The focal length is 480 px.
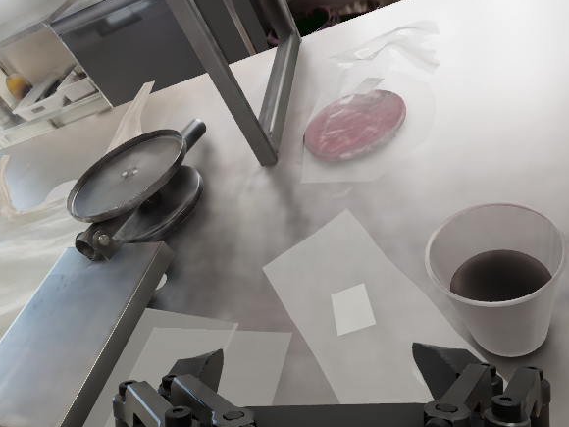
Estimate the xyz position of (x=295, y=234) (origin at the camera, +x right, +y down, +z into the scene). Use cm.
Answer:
(1.1, 2.0, 47.5)

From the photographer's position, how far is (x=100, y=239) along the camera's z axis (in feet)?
1.66

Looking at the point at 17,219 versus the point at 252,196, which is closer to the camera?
the point at 252,196

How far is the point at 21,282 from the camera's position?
2.049 feet

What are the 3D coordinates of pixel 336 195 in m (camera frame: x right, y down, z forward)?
(0.052, -0.018, 0.490)

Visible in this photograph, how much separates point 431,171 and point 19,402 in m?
0.43

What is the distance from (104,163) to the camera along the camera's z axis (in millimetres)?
629

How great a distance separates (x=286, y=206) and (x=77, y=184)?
10.90 inches

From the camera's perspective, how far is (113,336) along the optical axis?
0.44 meters

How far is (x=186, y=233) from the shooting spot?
0.55 meters

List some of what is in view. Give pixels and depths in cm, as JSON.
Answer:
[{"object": "wrapped meat disc", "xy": [355, 134], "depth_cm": 52.5}]

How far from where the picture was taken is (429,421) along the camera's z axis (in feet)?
0.37

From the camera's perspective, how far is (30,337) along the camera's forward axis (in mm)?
483

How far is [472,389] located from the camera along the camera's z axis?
128 millimetres

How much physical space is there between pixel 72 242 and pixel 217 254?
0.835ft

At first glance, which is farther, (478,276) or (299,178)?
(299,178)

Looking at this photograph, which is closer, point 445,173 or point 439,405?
point 439,405

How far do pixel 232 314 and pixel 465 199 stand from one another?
22.8 centimetres
